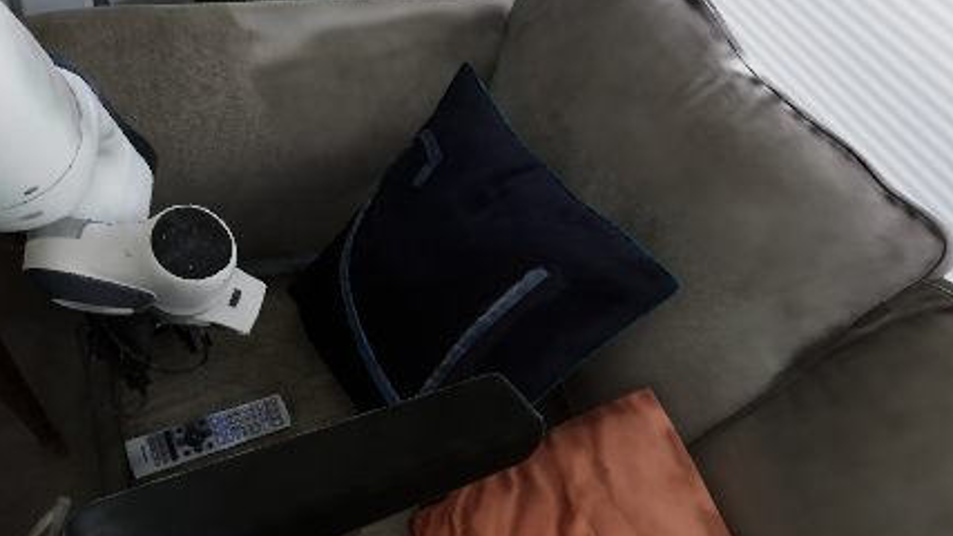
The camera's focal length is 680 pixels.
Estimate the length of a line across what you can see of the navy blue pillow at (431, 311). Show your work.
True span ≈ 37.1 cm
Opposite edges: (346, 394), (562, 185)
Span in the image = √((562 - 346)² + (394 - 185)²) = 301 px
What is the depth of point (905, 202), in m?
0.691
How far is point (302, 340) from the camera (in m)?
0.968
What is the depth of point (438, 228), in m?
0.790
